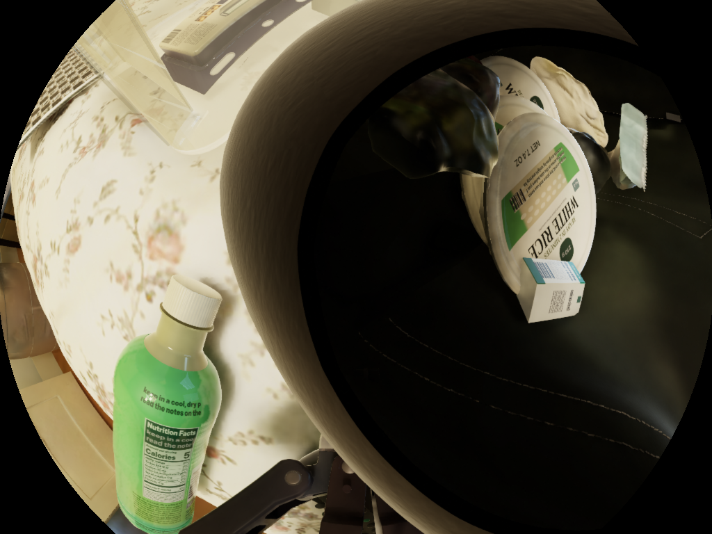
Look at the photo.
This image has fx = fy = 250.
As the crow flies, the green bottle at [165, 368] to the rice bowl at [526, 200] is 0.220 m.
From where the picture was taken, the white carton at [547, 285] is about 0.122 m away.
Checking the rice bowl at [526, 200] against the green bottle at [165, 368], the one with less depth is the green bottle.
In camera coordinates, the surface at [603, 152] has a depth of 0.126 m.
Measured from the camera, the closer of the surface at [426, 389] and the surface at [300, 421] is the surface at [426, 389].
The camera sees the surface at [500, 65] at a depth of 0.148 m.
In this image, the depth of the surface at [308, 521] is roughly 0.130 m.
